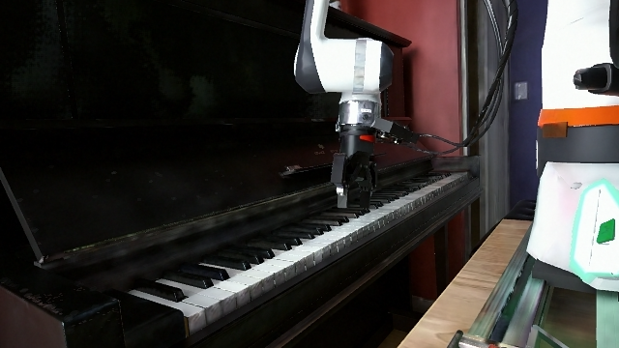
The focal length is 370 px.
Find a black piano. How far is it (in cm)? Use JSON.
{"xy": [79, 179], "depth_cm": 51.4}
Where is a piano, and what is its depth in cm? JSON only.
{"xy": [337, 16], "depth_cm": 112.0}
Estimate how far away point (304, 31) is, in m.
0.648
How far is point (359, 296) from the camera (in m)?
1.497
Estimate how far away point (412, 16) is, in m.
1.700
